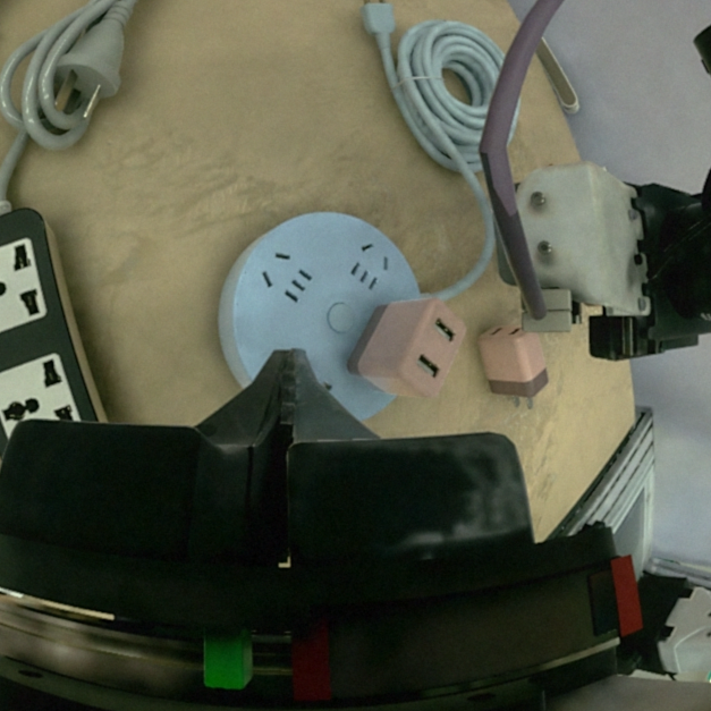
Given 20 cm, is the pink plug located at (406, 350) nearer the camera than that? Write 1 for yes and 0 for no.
1
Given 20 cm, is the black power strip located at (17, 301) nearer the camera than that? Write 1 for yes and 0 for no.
1
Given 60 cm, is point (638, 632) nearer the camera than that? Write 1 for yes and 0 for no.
1
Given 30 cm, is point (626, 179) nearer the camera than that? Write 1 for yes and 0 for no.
0
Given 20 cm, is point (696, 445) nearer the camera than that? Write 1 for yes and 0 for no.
0
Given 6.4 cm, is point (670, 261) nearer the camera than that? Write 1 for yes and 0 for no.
0
